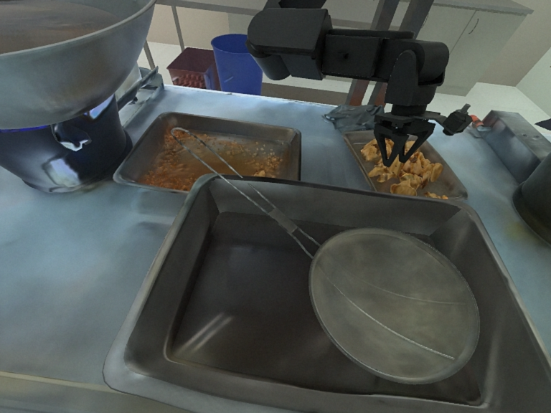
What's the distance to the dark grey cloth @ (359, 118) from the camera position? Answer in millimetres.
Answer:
Looks like 712 mm.
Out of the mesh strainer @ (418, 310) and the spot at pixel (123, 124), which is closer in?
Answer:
Closer: the mesh strainer @ (418, 310)
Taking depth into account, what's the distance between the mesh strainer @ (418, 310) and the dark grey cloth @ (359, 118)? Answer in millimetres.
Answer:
approx 572 mm
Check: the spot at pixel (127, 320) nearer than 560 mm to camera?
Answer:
yes
